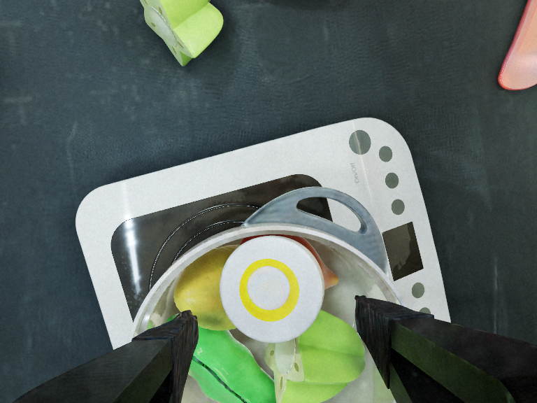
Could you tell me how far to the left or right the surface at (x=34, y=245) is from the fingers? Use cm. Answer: left 13.5
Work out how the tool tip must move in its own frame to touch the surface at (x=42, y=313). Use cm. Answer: left 13.3, down 5.8, forward 9.0
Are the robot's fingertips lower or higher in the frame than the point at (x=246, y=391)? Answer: higher
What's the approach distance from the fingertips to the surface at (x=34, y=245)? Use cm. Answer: 10.1
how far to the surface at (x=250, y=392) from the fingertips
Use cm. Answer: 6.7
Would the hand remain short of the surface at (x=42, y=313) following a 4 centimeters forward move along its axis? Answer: yes
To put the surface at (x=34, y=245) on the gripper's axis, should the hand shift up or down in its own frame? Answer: down
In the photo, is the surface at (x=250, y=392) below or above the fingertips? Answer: below
